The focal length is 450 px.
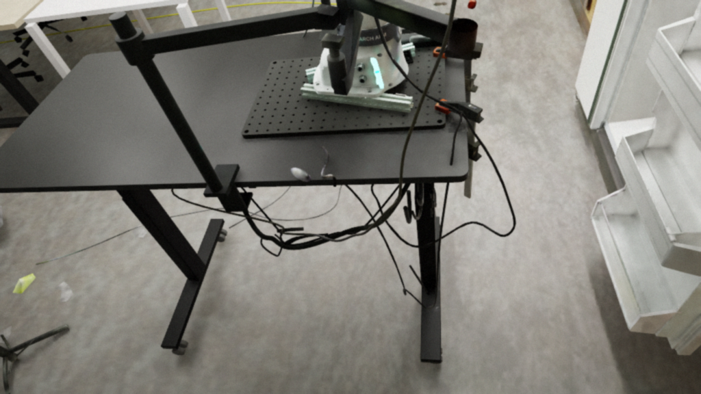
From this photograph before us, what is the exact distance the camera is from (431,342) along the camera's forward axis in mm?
1545

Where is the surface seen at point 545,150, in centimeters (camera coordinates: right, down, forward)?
(92.8, -22.3, 213.7)

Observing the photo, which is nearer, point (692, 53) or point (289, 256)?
point (692, 53)

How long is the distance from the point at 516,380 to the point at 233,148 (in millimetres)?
1193

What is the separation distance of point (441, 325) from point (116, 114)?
1.278 m

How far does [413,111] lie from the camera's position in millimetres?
980

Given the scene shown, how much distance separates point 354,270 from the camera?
1888 mm

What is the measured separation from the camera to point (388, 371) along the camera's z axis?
1.593m

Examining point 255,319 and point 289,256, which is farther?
point 289,256

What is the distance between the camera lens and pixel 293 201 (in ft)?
7.237

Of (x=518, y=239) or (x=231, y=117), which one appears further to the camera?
(x=518, y=239)

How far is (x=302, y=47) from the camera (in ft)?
4.166

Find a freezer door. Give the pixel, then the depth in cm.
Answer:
[592,85], 196.8 cm

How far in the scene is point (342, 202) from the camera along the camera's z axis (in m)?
2.147

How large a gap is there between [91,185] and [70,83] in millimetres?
541

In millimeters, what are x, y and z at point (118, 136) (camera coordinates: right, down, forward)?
(-584, -153, 1135)

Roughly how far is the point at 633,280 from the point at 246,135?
127.1 centimetres

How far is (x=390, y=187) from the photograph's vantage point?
215.3cm
